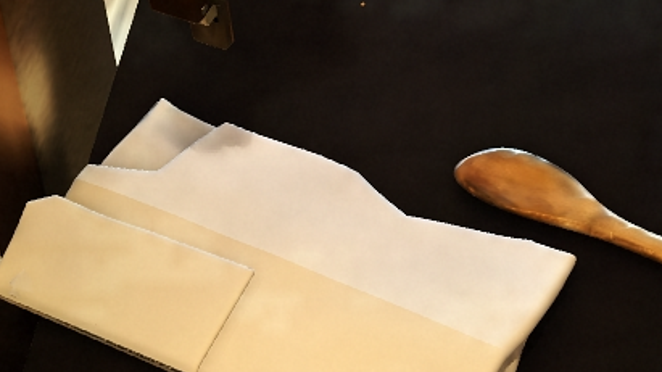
I'd like the distance from the camera to the white towel near 165,245. Answer: 1.79 meters
I'd like the distance from the camera to point 281,263. Answer: 1.77 meters
I'd like the distance from the camera to point 95,298. Answer: 1.78 meters
I'd like the distance from the camera to the wooden spoon near 521,189. Answer: 1.82 meters
I'd like the distance from the camera to point 382,13. Answer: 1.91 meters
I'd like the distance from the camera to point 509,153. Answer: 1.83 meters
From the camera, how far is point 18,330? Answer: 2.59 meters
Need depth of point 60,371 from the camera. Answer: 1.78 meters
